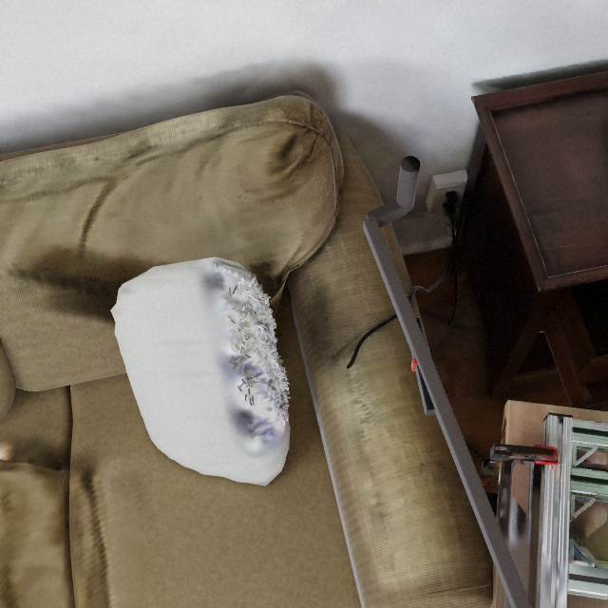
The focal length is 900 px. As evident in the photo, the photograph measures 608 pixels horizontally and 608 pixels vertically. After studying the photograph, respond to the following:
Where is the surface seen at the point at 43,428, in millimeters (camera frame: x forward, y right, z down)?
(1687, -489, 234)

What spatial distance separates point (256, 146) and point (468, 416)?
100.2cm

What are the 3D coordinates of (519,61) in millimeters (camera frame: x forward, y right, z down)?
(1738, 416, -469)

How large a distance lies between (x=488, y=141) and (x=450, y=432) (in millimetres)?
871

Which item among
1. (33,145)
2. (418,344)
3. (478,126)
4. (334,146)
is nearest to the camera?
(418,344)

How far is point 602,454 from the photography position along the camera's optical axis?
141.5 centimetres

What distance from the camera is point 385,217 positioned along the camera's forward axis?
1086 millimetres

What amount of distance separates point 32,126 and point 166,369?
1.732 ft

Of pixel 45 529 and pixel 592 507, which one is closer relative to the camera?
pixel 592 507

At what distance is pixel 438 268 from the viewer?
2.361 meters

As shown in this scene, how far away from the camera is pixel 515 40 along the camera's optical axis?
167.8 cm

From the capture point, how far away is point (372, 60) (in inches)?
64.99

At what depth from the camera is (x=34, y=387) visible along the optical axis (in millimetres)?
1672

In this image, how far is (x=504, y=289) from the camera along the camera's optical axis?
1903 mm

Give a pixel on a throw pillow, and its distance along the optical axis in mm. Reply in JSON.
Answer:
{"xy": [186, 361], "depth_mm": 1456}

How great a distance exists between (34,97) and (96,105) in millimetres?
109

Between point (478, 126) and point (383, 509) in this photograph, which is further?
point (478, 126)

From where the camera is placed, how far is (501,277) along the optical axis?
1914 millimetres
